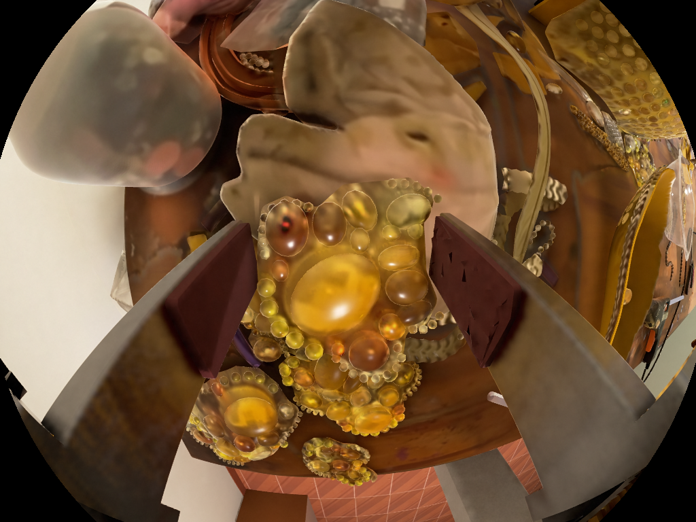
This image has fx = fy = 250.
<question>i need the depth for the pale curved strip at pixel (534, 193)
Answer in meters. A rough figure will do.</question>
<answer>0.11 m</answer>
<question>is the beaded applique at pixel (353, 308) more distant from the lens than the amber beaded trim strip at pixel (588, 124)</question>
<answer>no</answer>
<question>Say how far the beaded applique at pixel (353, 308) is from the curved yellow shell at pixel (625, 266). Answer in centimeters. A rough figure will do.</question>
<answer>18 cm</answer>
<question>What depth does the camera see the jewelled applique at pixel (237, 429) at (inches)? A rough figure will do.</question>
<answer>4 in</answer>
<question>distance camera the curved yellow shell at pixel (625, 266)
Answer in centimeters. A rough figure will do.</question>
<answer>9 cm</answer>
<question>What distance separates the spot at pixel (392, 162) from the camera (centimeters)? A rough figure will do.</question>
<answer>9 cm</answer>
